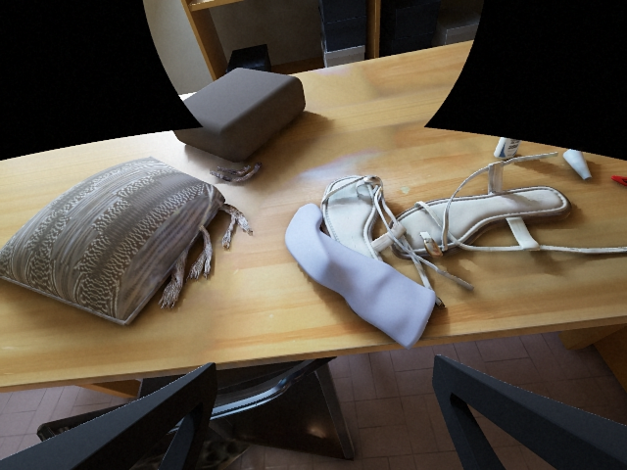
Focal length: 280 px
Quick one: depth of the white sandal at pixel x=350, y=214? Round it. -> 0.44 m
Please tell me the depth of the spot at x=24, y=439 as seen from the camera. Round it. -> 1.05 m
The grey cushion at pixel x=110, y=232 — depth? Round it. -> 0.40 m
